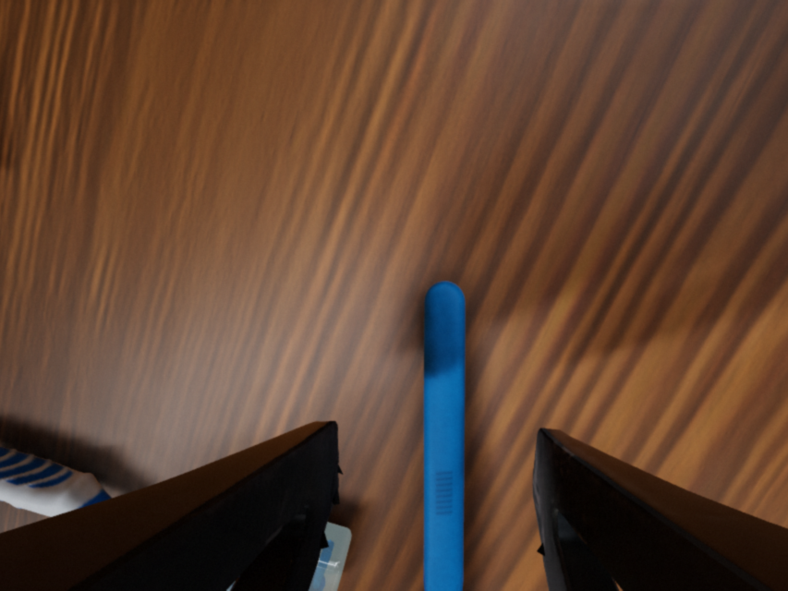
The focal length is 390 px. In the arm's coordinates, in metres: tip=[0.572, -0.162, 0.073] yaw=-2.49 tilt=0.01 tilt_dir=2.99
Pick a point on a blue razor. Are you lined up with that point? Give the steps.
Blue razor: at (448, 342)
Where the gripper would land: (435, 407)
Offset right in the picture ≈ 0.004 m
Offset up in the picture ≈ 0.016 m
Picture right, in the arm's axes = (cos(yaw), sin(yaw)) = (cos(-2.49), sin(-2.49)) = (-0.795, -0.606)
Picture up, in the arm's axes = (-sin(yaw), cos(yaw)) = (0.606, -0.795)
Move = offset right × picture right + offset up × picture up = 0.004 × (-0.795, -0.606) + 0.016 × (0.606, -0.795) = (0.007, -0.015) m
Goal = tip + move = (0.572, -0.162) + (0.007, -0.015) = (0.579, -0.177) m
Length of the move = √(0.007² + (-0.015)²) = 0.017 m
Lined up (within 0.02 m)? 0.017 < 0.02, so yes
